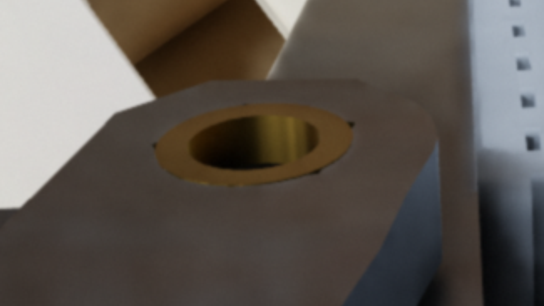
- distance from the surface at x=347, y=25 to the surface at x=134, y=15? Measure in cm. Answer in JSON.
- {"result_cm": 19.2}
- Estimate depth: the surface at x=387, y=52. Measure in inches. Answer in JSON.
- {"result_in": 2.6}
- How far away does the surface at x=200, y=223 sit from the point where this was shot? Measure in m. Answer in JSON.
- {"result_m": 0.042}
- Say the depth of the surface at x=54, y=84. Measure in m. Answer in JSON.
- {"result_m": 0.171}
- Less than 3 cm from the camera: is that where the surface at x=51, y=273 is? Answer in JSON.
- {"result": false}
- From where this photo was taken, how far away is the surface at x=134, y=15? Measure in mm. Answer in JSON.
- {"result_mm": 259}
